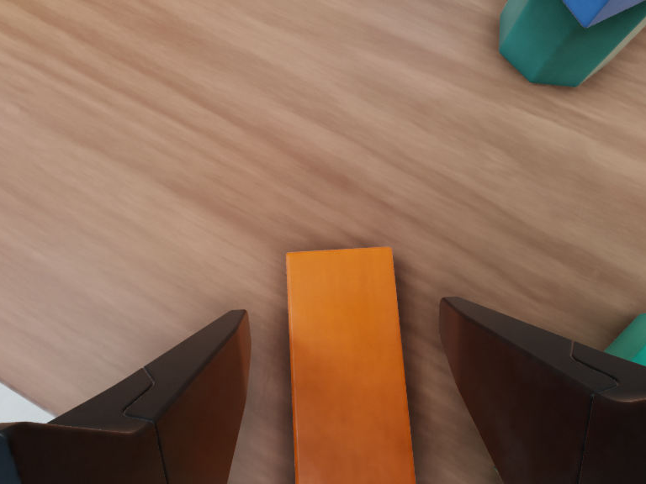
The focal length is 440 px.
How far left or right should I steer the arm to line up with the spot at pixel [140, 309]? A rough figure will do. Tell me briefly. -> Roughly 6 cm left.
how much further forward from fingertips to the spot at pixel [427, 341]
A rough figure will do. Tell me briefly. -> That'd be 1 cm.
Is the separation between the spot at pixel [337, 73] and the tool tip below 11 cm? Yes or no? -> Yes.
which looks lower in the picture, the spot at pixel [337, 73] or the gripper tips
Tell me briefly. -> The gripper tips are lower in the picture.
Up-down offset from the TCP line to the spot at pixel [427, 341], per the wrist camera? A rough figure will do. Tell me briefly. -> Target offset 1 cm down.
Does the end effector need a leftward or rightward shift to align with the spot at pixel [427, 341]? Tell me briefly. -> Right, that's it.
